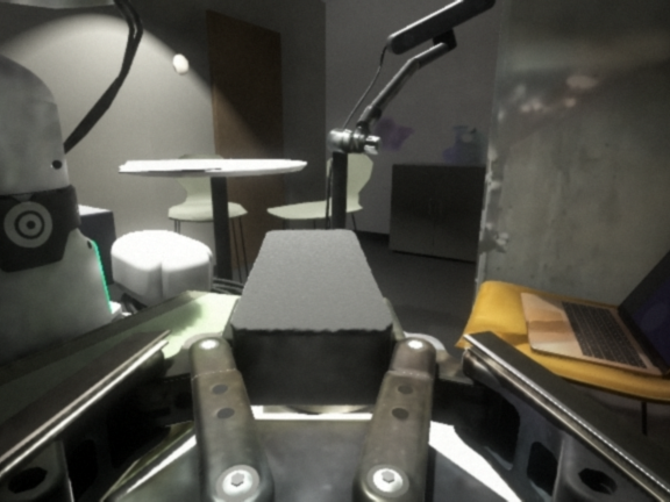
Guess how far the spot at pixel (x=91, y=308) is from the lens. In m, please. 0.354 meters.
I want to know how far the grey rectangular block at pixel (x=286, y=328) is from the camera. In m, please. 0.123 meters.
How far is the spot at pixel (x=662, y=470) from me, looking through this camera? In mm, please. 77 millimeters.
